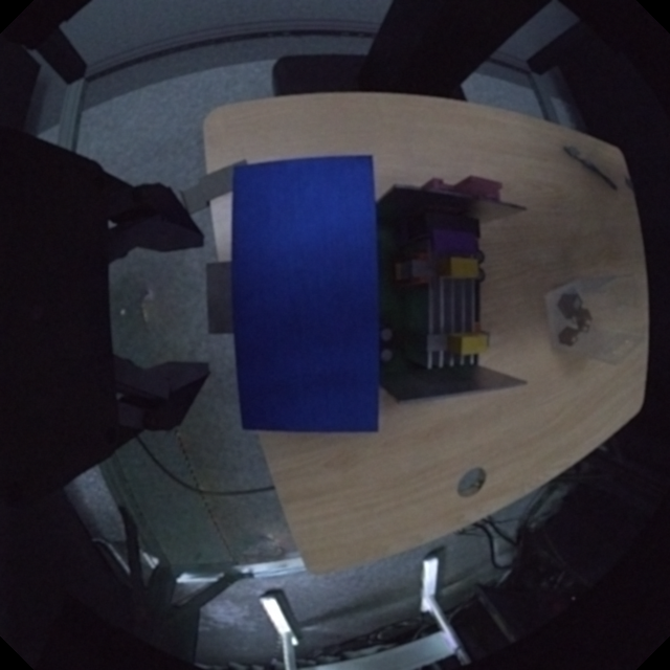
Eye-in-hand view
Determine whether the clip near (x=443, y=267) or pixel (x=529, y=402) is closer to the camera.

The clip near (x=443, y=267).

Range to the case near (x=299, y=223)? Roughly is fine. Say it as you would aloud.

Six inches.

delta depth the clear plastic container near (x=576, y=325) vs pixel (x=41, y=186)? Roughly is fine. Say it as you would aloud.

Eleven inches.

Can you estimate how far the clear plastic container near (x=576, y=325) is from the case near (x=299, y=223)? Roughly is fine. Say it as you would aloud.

Fourteen inches.

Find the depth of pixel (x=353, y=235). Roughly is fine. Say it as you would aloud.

Six inches.

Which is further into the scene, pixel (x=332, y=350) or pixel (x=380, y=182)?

Pixel (x=380, y=182).

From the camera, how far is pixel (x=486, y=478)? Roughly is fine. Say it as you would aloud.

Fifteen inches.

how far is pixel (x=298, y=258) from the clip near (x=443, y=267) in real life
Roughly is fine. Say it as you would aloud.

Five inches.

